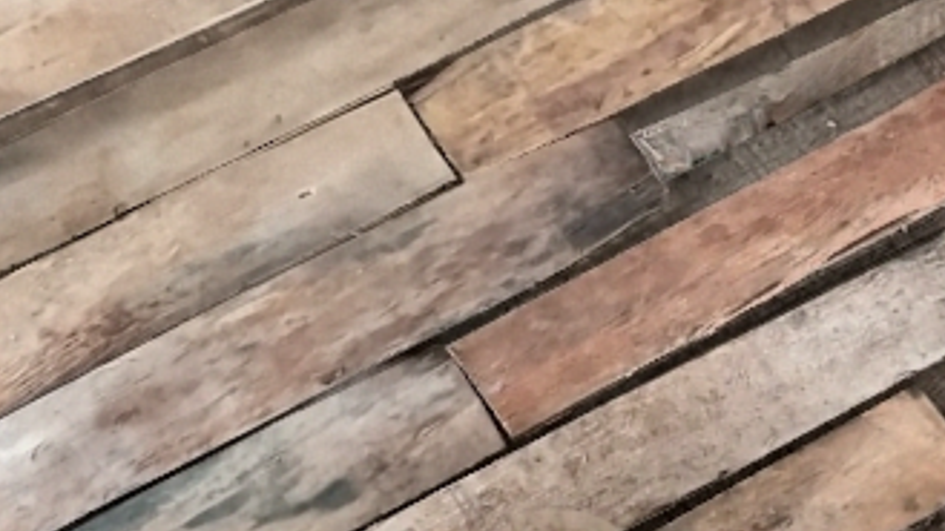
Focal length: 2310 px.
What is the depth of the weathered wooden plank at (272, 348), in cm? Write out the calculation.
Actual size ≈ 8.0 cm
Endpoints: (242, 290), (301, 404)
Size in the image = √((301 - 242)² + (404 - 290)²) = 128 px
Depth = focal length · actual size / size in the image = 2310 · 8.0 / 128 = 144.4 cm
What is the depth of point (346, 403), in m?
1.370
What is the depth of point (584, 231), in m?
1.438
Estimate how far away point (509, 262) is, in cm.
142.2
